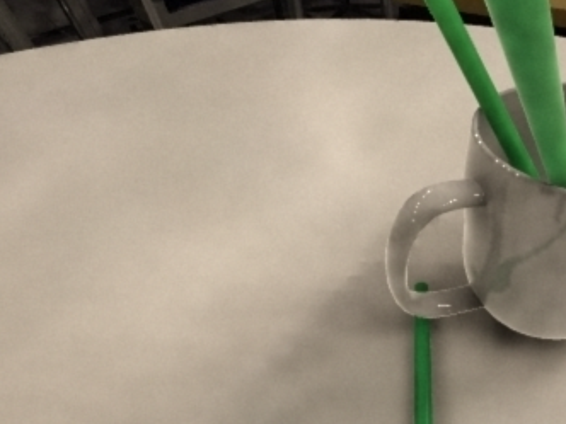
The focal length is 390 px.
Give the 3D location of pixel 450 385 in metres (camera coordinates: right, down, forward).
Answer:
(0.075, 0.079, 0.153)

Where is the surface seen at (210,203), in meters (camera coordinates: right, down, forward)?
(-0.041, -0.001, 0.315)

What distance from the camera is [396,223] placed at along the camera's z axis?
5.40 inches

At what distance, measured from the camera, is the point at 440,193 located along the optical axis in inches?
5.02

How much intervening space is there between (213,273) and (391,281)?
0.435 feet

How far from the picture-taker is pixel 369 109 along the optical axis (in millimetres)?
390

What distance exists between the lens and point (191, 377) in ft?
0.66

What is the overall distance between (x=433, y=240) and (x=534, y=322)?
0.10 meters

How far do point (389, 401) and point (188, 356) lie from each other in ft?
0.34

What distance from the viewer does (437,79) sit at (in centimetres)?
42.1

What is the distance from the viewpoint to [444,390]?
0.15 meters

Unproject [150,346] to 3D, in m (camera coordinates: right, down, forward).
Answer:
(-0.060, 0.071, 0.222)

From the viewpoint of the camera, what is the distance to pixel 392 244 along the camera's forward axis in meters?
0.14

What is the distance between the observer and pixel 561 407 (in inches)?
5.01

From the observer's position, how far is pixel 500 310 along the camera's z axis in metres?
0.14
